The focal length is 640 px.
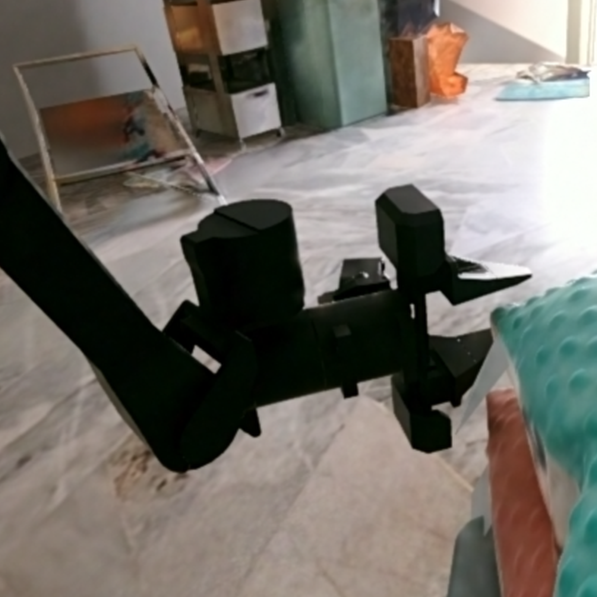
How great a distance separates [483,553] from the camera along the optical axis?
1.298 ft

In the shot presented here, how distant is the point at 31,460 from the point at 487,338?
2.688 ft

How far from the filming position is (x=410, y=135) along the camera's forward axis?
231.5 cm

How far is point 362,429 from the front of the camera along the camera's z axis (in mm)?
954

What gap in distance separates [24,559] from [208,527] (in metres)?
0.234

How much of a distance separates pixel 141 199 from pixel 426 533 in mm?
1599

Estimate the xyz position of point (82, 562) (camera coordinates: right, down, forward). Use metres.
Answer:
(-0.265, 0.327, 0.830)

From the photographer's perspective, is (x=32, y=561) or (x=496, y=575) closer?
(x=496, y=575)

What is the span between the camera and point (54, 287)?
0.312m

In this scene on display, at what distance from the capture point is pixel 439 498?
0.812m

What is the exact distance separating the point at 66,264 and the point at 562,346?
235 mm

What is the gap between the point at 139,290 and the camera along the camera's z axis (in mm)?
1502

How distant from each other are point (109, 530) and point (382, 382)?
1.487 ft

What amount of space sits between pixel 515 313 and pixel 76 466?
2.613 feet

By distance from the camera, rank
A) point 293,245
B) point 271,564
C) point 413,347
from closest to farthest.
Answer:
point 293,245
point 413,347
point 271,564

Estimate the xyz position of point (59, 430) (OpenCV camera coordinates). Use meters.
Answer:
(-0.383, 0.214, 1.080)

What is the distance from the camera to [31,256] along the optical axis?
0.301 m

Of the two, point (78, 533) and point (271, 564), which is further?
point (78, 533)

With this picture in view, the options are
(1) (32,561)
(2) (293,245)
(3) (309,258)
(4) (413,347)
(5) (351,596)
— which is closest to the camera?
(2) (293,245)

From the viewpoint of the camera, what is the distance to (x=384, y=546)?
2.507 feet

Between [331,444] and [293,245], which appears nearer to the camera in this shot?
[293,245]

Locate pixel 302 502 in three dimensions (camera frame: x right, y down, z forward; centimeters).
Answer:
(0.6, 26.8, 84.9)

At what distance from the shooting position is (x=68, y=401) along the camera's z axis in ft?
3.776
